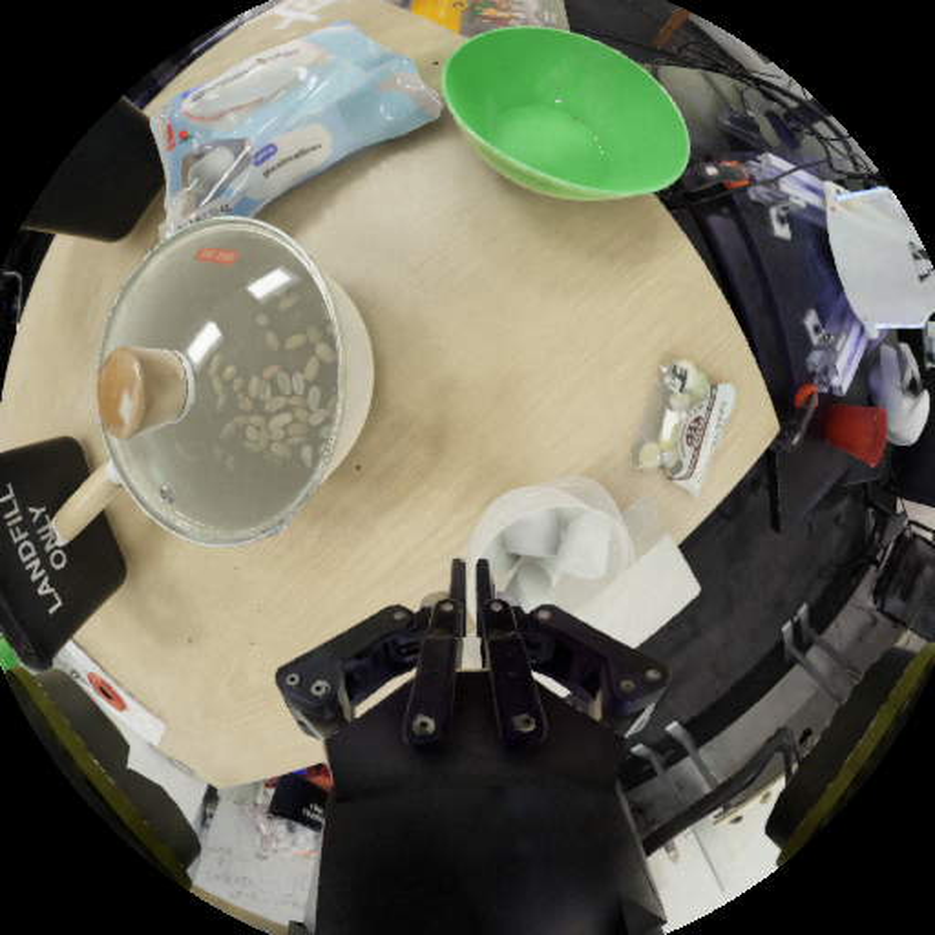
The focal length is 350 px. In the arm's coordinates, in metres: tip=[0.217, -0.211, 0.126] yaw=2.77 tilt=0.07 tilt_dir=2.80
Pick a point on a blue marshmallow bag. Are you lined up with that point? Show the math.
Blue marshmallow bag: pixel (293, 117)
Going straight down, the gripper lands at: (462, 516)
Error right in the picture ~ -0.102 m
Error up in the picture ~ 0.265 m
Picture right, in the arm's axes = (cos(yaw), sin(yaw)) = (cos(2.77), sin(2.77)) = (-0.932, 0.363)
Picture up, in the arm's axes = (-sin(yaw), cos(yaw)) = (-0.363, -0.932)
Move = error right * picture right + error up * picture up = -0.102 * (-0.932, 0.363) + 0.265 * (-0.363, -0.932) = (-0.001, -0.284) m
Goal = tip + move = (0.217, -0.211) + (-0.001, -0.284) = (0.216, -0.495) m
Distance to move = sqrt((-0.001)**2 + (-0.284)**2) = 0.284 m
Lined up (within 0.02 m)? 0.284 >= 0.02, so no
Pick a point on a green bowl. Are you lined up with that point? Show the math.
Green bowl: pixel (634, 139)
Going straight down, the gripper lands at: (462, 516)
Error right in the picture ~ 0.123 m
Error up in the picture ~ 0.286 m
Picture right, in the arm's axes = (cos(yaw), sin(yaw)) = (cos(2.77), sin(2.77)) = (-0.932, 0.363)
Picture up, in the arm's axes = (-sin(yaw), cos(yaw)) = (-0.363, -0.932)
Move = error right * picture right + error up * picture up = 0.123 * (-0.932, 0.363) + 0.286 * (-0.363, -0.932) = (-0.218, -0.222) m
Goal = tip + move = (0.217, -0.211) + (-0.218, -0.222) = (-0.001, -0.433) m
Distance to move = sqrt((-0.218)**2 + (-0.222)**2) = 0.311 m
Lined up (within 0.02 m)? 0.311 >= 0.02, so no
